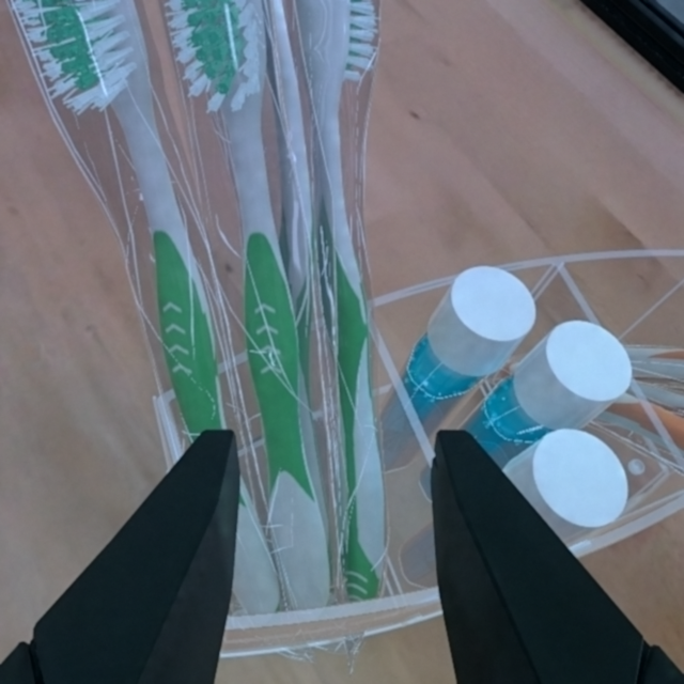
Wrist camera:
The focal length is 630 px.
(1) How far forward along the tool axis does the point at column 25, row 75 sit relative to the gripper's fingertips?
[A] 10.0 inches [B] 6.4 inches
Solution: A
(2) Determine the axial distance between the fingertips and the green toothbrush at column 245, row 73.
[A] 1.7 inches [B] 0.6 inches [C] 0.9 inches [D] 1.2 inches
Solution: A
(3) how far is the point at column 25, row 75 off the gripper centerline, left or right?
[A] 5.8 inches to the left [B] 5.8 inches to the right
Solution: A
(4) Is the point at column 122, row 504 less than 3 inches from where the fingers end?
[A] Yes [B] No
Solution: B
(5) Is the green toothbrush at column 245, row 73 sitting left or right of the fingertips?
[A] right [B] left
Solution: B
